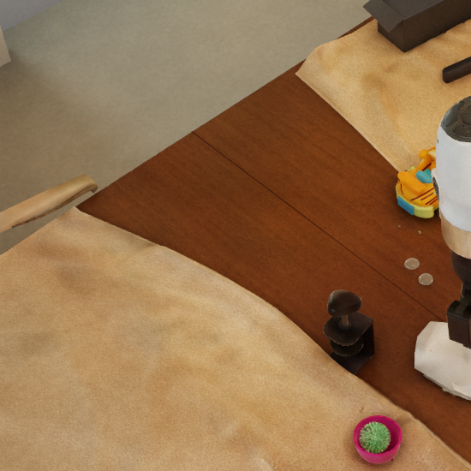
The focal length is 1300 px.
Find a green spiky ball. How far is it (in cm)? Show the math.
Pixel: (372, 438)
Endpoints: (359, 437), (390, 437)
Span in pixels = 390 - 359 = 31 px
Physical span ≈ 3.8 cm
Depth = focal length * physical span / span in pixels = 1300 * 3.8 / 31 = 159.4 cm
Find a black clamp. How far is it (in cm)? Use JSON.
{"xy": [347, 338], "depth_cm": 165.4}
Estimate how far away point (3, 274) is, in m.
1.853
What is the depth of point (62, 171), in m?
3.079
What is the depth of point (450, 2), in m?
2.120
